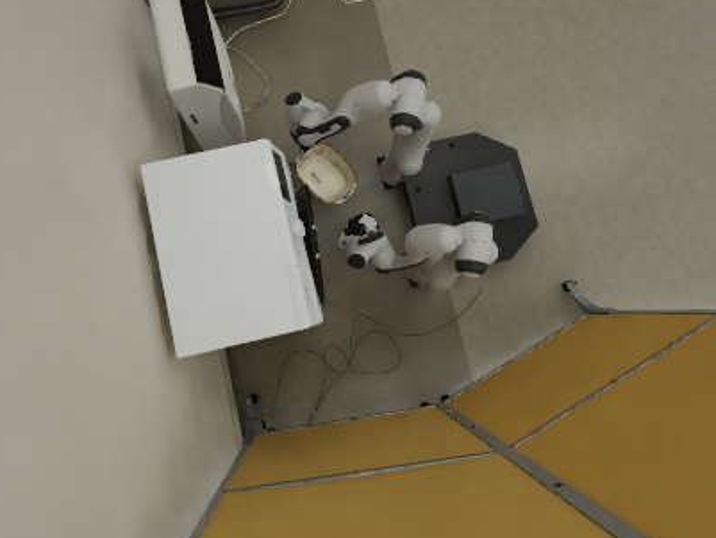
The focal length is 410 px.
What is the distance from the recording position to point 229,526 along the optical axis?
984 mm

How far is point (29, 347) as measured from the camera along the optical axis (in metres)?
0.589

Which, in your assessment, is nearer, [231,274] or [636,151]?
[231,274]

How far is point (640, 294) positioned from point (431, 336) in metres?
1.070

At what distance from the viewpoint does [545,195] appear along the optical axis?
2.188 m

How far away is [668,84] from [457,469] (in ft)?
7.647

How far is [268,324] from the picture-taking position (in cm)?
115.9

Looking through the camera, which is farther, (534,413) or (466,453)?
(534,413)

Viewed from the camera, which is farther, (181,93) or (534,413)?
(534,413)

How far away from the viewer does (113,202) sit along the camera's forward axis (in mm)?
1012

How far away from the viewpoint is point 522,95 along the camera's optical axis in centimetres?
223.1

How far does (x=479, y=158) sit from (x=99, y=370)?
1805 mm

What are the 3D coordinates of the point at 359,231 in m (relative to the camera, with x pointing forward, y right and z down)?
(1.796, -0.001, -0.163)

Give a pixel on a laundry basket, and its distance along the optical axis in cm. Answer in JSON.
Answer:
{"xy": [320, 172], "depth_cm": 202.8}

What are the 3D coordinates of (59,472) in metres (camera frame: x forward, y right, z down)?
(0.601, -0.466, 0.317)

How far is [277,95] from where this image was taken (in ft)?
6.780

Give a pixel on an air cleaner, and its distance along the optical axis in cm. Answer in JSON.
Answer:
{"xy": [183, 22], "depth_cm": 131.9}

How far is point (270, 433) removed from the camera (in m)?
1.800

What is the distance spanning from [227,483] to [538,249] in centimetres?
175.2
